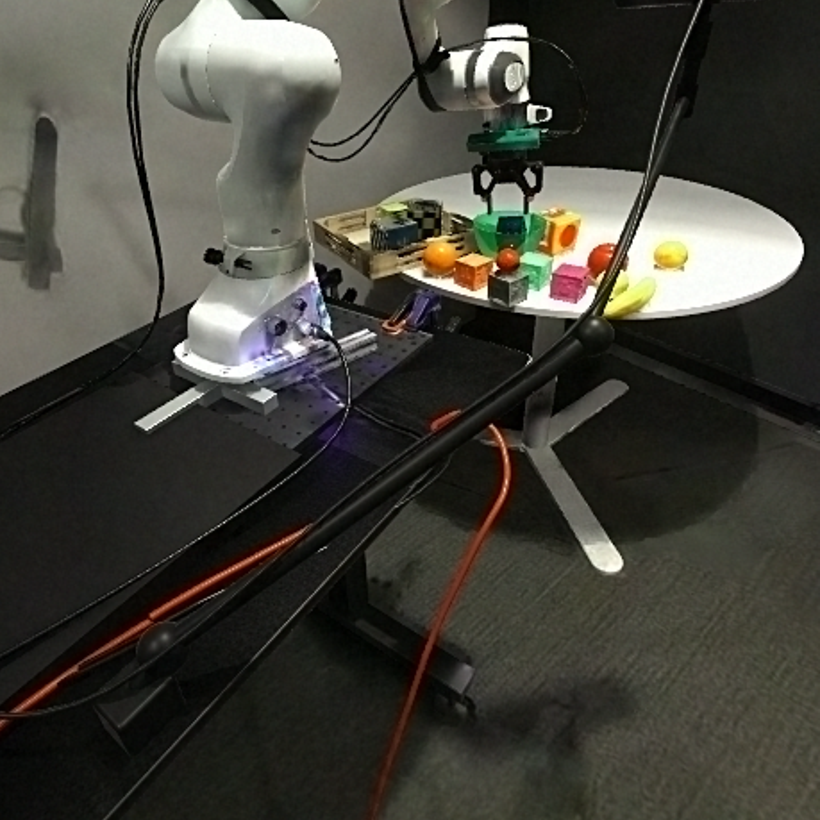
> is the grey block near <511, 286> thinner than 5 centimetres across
No
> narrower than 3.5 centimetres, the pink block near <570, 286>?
No
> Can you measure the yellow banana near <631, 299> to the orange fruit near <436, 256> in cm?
37.2 centimetres
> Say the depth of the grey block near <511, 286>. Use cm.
109.2 centimetres
